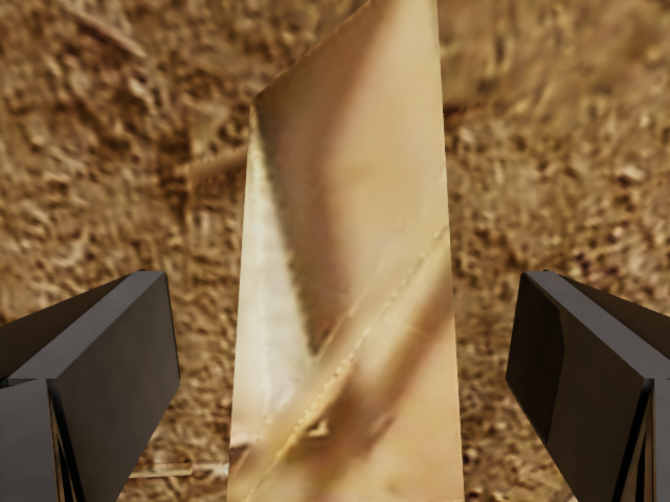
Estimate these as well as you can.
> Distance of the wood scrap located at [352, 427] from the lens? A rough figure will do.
0.11m
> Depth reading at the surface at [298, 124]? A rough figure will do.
0.09m
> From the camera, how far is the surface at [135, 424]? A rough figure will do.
0.07m
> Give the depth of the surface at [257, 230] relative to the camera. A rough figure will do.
0.10m
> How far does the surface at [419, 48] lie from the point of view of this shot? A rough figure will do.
0.09m
